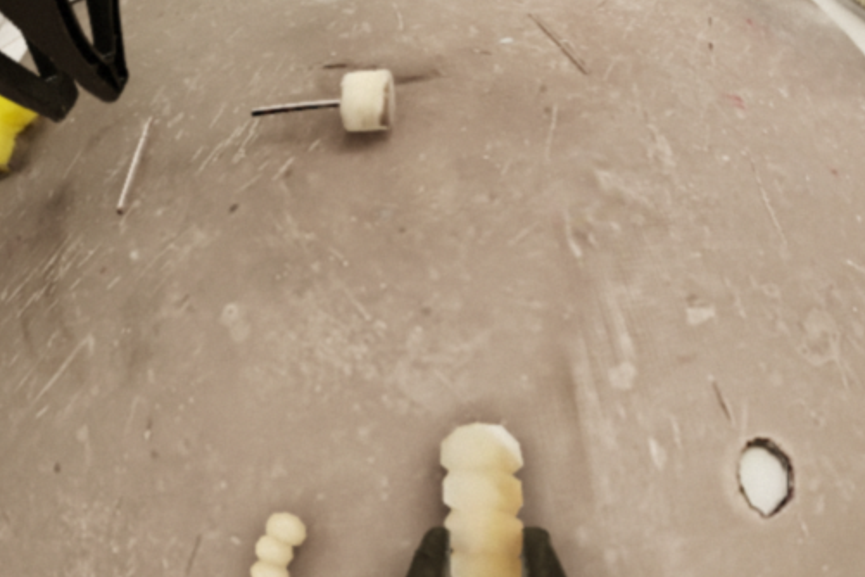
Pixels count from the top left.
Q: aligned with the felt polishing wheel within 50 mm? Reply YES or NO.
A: NO
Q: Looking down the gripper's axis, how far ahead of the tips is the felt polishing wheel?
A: 95 mm
